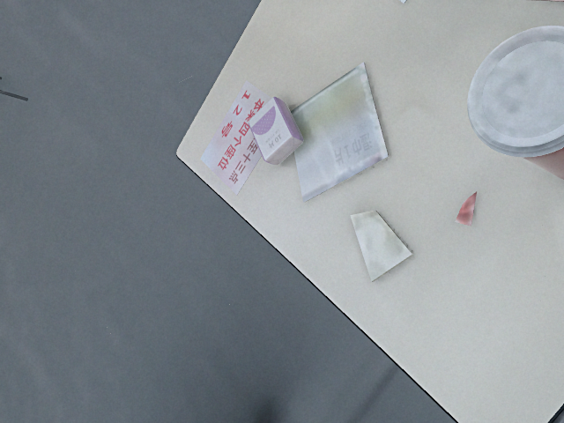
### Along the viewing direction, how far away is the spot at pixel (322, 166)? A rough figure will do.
The camera is 25 in from the spot at pixel (322, 166).

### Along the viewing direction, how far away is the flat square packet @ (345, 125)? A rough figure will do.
The camera is 24 in from the flat square packet @ (345, 125).

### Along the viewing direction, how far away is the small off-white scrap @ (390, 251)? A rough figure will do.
The camera is 22 in from the small off-white scrap @ (390, 251).

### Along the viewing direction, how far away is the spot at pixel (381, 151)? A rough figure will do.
The camera is 23 in from the spot at pixel (381, 151).

